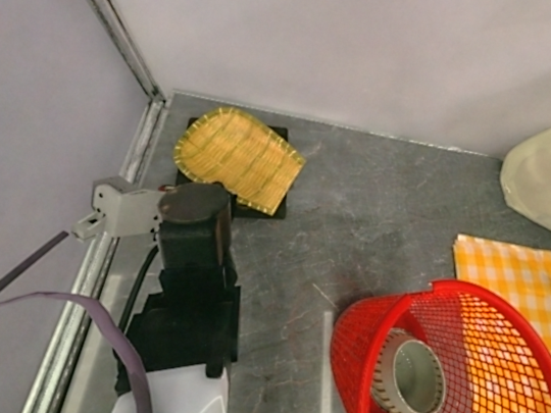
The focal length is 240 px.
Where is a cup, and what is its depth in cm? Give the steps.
Pixel: (405, 370)
Edges: (377, 397), (441, 369)
Size in the image = sqrt((441 - 377)^2 + (397 - 369)^2) = 70 px
Actual size: about 10.4 cm
Depth = focal length * actual size / size in the image = 240 * 10.4 / 70 = 35.7 cm
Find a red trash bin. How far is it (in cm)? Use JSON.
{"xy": [362, 326], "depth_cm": 30.8}
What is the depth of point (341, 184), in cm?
54.1
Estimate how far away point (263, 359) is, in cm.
39.5
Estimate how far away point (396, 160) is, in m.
0.599
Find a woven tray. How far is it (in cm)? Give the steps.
Pixel: (263, 157)
Edges: (189, 127), (287, 188)
Size in the image = sqrt((287 - 189)^2 + (188 - 127)^2) = 115 px
Actual size: about 20.9 cm
Depth = focal length * actual size / size in the image = 240 * 20.9 / 115 = 43.6 cm
